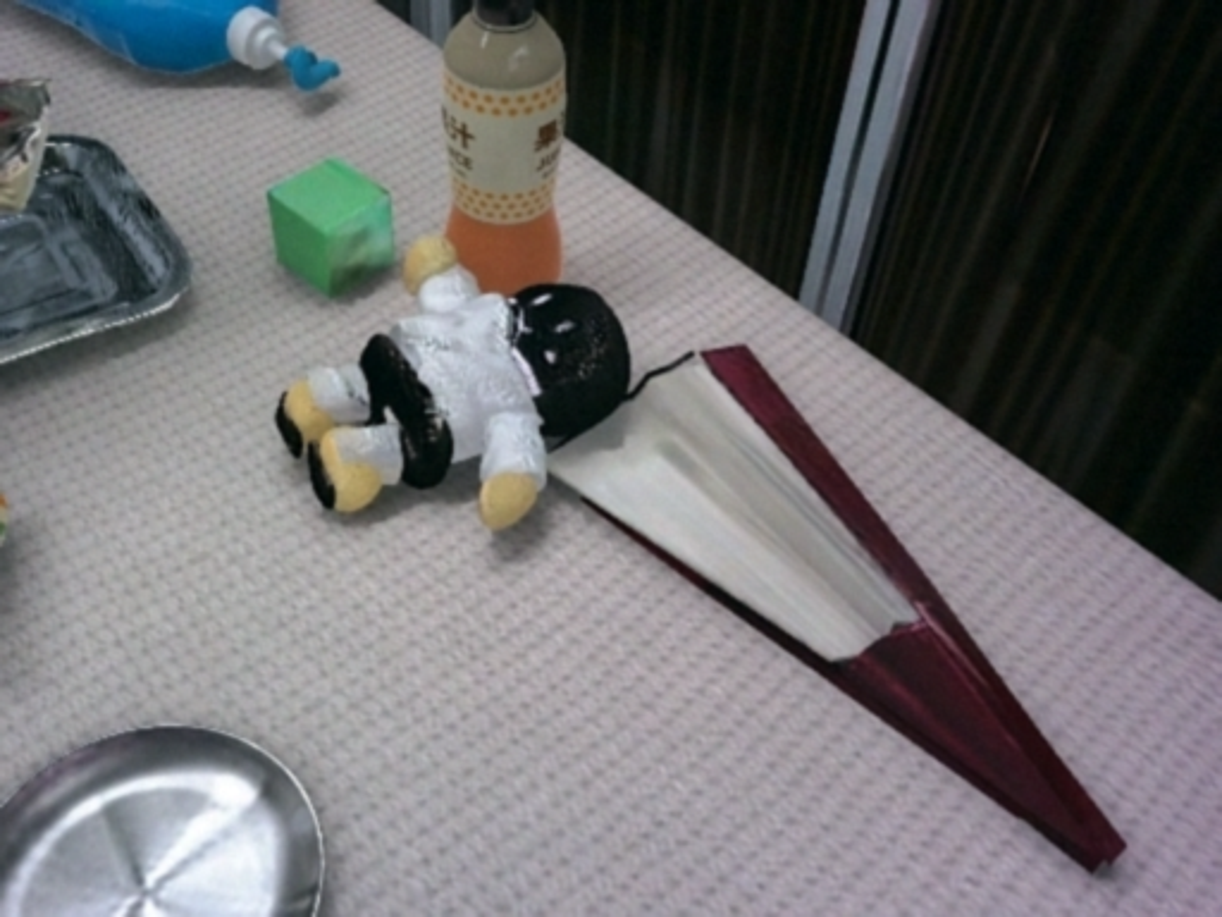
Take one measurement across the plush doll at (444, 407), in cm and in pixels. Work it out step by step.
Actual span ≈ 15.4 cm
Opposite edges: (354, 510), (554, 284)
Apparent span = √((554 - 354)² + (510 - 284)²) = 302 px
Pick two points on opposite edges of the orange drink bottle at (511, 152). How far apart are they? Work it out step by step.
Actual span ≈ 5.9 cm
Opposite edges: (446, 152), (560, 152)
Apparent span = 560 - 446 = 114 px
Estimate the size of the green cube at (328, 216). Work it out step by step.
Actual span ≈ 6.9 cm
Opposite edges: (304, 172), (363, 281)
Apparent span = √((363 - 304)² + (281 - 172)²) = 124 px
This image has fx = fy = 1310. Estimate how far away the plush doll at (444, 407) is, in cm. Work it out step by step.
Depth = focal length × actual span / apparent span = 1310 × 15.4 / 302 = 66.8 cm
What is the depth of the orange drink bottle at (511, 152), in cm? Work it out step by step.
Depth = focal length × actual span / apparent span = 1310 × 5.9 / 114 = 67.8 cm
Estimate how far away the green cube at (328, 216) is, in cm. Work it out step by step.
Depth = focal length × actual span / apparent span = 1310 × 6.9 / 124 = 72.9 cm
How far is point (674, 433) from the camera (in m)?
0.69
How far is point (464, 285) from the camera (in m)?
0.69
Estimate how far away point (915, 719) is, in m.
0.59
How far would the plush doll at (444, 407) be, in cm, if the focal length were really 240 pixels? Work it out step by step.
Depth = focal length × actual span / apparent span = 240 × 15.4 / 302 = 12.2 cm
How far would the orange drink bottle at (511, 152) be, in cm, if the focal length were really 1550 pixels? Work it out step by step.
Depth = focal length × actual span / apparent span = 1550 × 5.9 / 114 = 80.2 cm
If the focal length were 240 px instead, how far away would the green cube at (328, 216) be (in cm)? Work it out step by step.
Depth = focal length × actual span / apparent span = 240 × 6.9 / 124 = 13.4 cm
